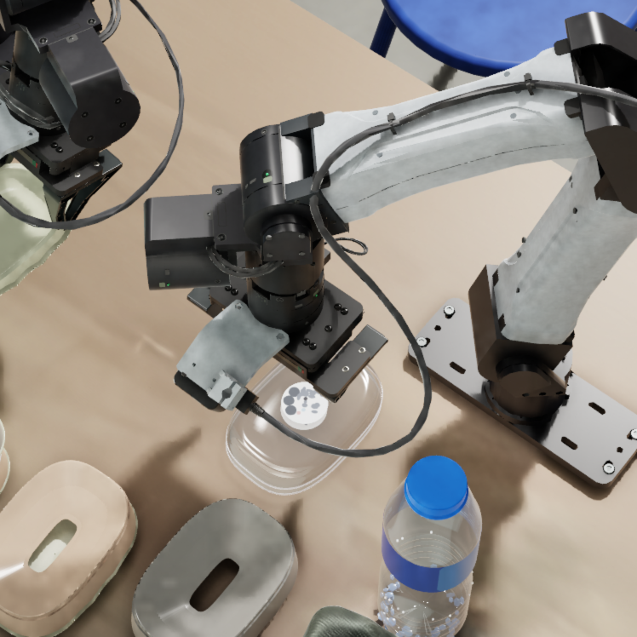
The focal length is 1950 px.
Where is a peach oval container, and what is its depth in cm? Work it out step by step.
Pixel: (69, 587)
Endpoints: (2, 509), (100, 586)
Apparent size = √((100 − 2)² + (586 − 509)²) = 125 px
True size ≈ 9.9 cm
Distance from the camera = focal length × true size / apparent size = 1950 × 9.9 / 125 = 154.4 cm
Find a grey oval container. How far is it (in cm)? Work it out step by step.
Pixel: (258, 532)
Endpoints: (148, 567), (297, 567)
Apparent size = 297 − 148 = 149 px
True size ≈ 11.6 cm
Distance from the camera = focal length × true size / apparent size = 1950 × 11.6 / 149 = 151.8 cm
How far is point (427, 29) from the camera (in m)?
2.188
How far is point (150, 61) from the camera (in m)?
1.817
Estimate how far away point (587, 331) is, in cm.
163.7
